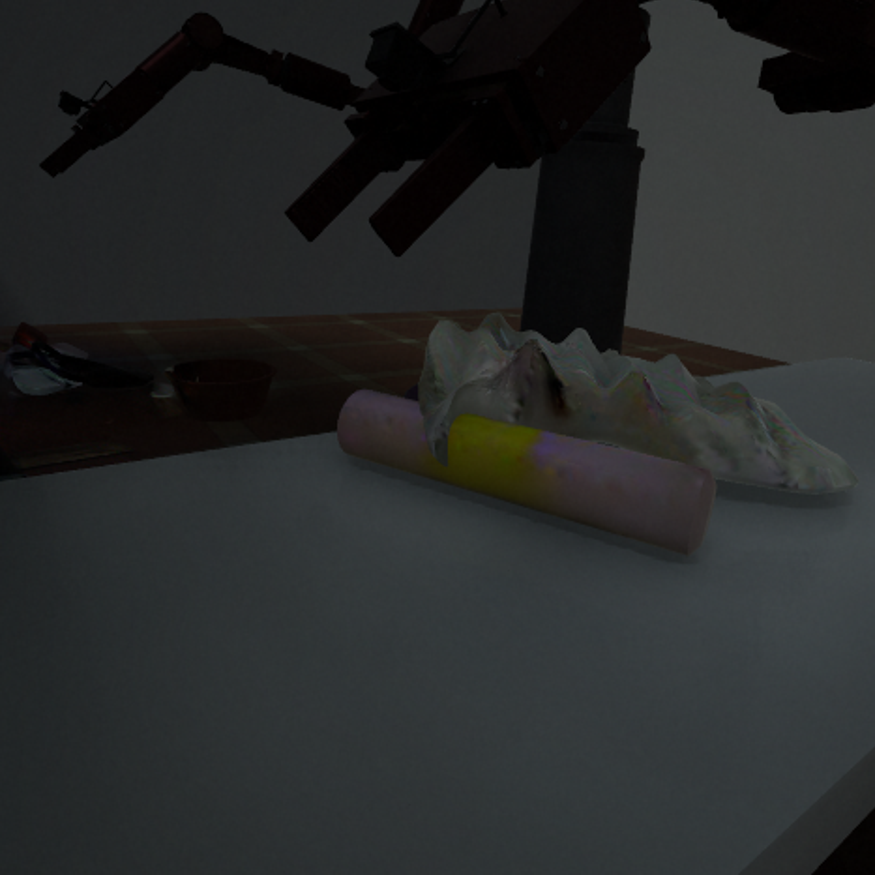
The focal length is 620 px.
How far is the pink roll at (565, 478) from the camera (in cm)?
24.6
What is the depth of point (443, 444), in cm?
24.1
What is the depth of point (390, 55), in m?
0.306
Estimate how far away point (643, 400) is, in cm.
27.0
